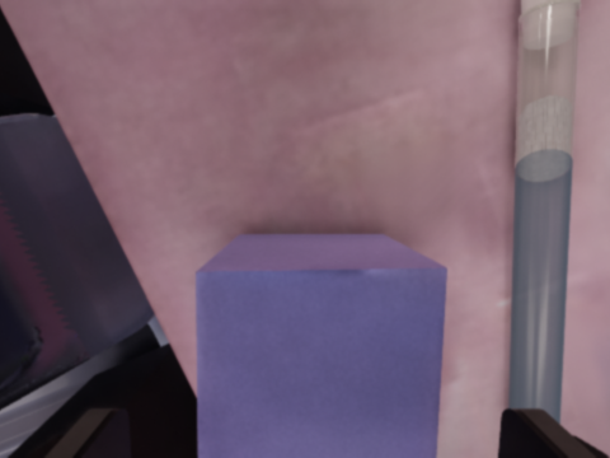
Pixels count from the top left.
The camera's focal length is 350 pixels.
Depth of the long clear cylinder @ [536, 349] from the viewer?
About 0.153 m.
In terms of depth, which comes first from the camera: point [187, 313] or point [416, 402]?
Point [416, 402].
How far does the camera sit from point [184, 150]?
About 0.157 m.
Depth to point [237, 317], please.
About 0.094 m.
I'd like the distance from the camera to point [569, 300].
About 0.170 m.
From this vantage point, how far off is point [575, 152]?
About 0.161 m.
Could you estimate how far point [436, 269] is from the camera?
About 0.094 m.
